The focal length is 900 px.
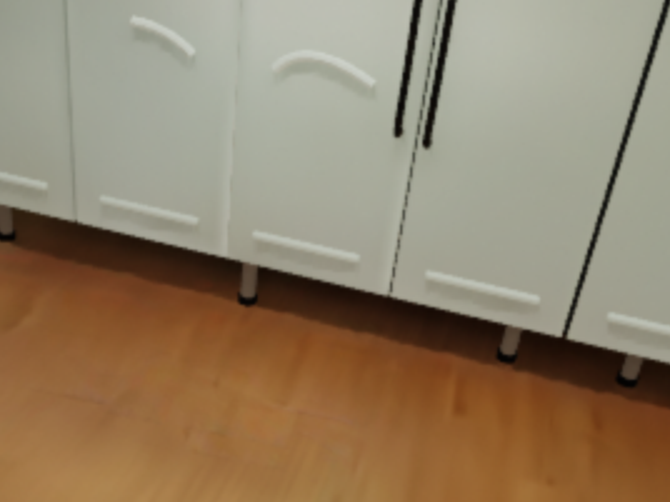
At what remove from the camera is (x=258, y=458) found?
169.6 cm

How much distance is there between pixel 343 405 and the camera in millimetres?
1877

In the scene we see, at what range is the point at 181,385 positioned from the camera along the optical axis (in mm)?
1873

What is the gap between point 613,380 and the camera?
6.840 ft

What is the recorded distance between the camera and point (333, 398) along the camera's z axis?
74.68 inches

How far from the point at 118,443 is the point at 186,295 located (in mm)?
577

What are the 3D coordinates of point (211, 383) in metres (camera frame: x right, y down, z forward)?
(-0.265, 0.288, 1.893)

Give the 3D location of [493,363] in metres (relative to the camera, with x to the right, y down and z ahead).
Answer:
(0.370, 0.269, 2.092)

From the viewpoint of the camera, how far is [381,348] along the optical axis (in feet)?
6.865

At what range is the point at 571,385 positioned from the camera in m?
2.046

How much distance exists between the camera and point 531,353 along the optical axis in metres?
2.150

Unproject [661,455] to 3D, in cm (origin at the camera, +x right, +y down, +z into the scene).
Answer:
(67.7, 43.1, 185.3)

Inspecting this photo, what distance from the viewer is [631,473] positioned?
1790 millimetres

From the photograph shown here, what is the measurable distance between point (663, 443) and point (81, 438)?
1.205 meters
